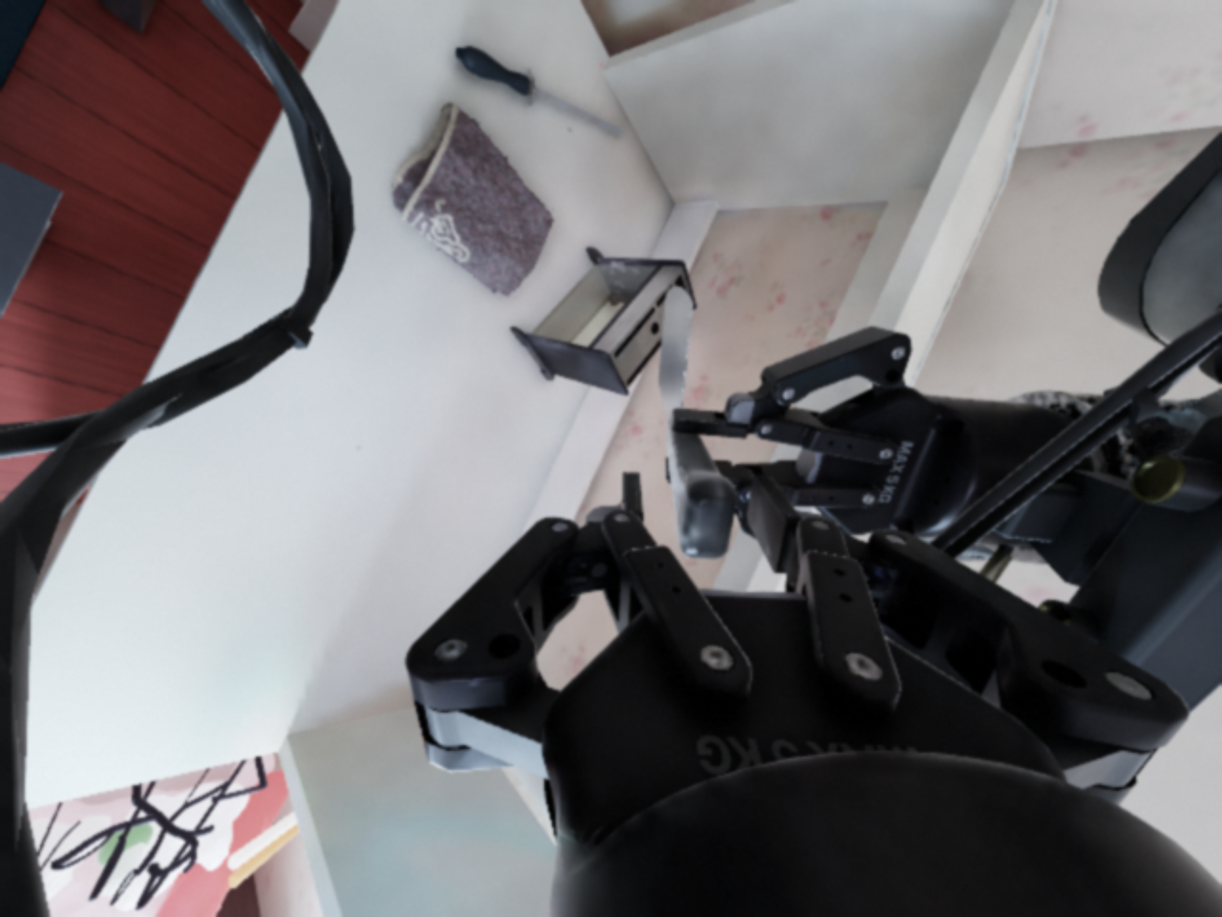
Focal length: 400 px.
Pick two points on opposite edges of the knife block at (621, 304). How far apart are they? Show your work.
Actual size ≈ 27.6 cm
Opposite edges: (550, 380), (665, 259)
Apparent size = √((665 − 550)² + (380 − 259)²) = 167 px
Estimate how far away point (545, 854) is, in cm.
61.7
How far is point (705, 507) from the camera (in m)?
0.138
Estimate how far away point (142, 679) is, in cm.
46.7
